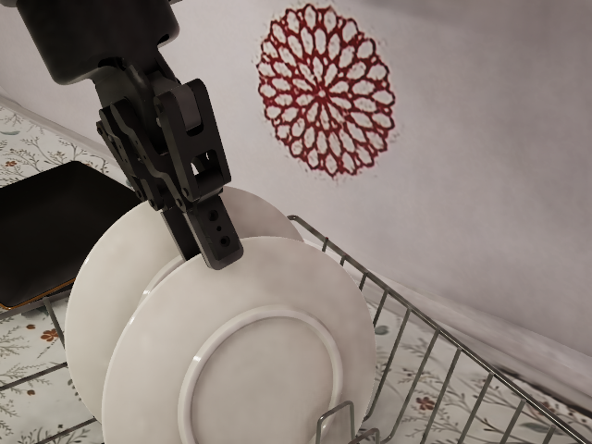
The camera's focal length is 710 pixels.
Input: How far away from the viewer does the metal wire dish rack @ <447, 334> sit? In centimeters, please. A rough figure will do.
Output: About 47 cm.
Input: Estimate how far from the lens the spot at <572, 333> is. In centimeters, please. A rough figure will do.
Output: About 61 cm.
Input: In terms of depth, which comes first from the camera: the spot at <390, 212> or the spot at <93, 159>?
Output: The spot at <390, 212>.
